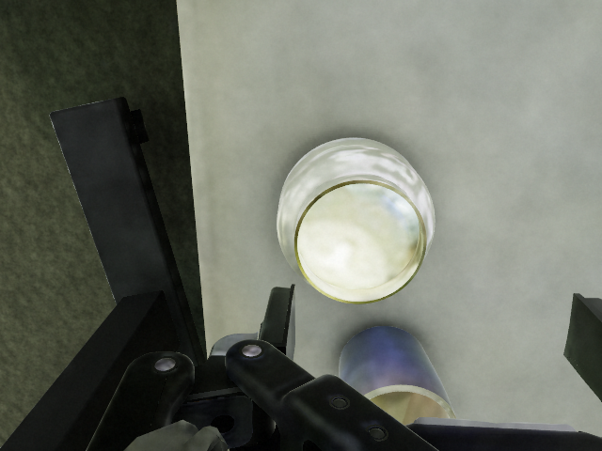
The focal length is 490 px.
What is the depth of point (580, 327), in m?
0.146
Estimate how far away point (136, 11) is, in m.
0.664
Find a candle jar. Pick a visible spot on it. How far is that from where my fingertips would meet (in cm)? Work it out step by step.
Where the fingertips would meet: at (421, 298), depth ~ 16.8 cm
Candle jar: at (327, 235), depth ~ 23.6 cm
Forward = object depth - fingertip depth = 23.6 - 16.8 = 6.8 cm
Right of the fingertips ~ -2.8 cm
Down from the fingertips ~ -2.0 cm
Total distance = sqrt(forward**2 + right**2 + down**2) = sqrt(6.8**2 + (-2.8)**2 + (-2.0)**2) = 7.6 cm
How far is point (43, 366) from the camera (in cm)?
84.5
